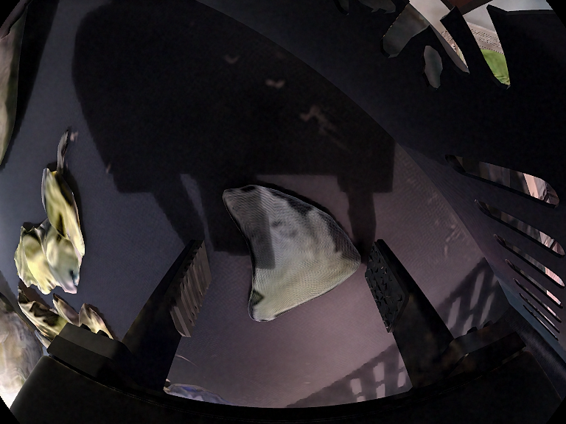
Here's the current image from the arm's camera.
Question: Robot self-check: advance 30 mm in gripper direction; still short of the spot at pixel (297, 130)? Answer yes or no.
Answer: no

Question: how far is the spot at pixel (195, 149) off the gripper centerline, left or right?
Answer: left by 42 mm

Question: Tell me which way, left or right, the TCP should go for the spot at pixel (121, 210).
Answer: left

Question: In the wrist camera image, does the gripper need to move up or down to point straight at the spot at pixel (121, 210)?
Answer: up

Question: How far ahead along the tool axis is the spot at pixel (195, 149) from the TCP?
Answer: approx. 12 mm

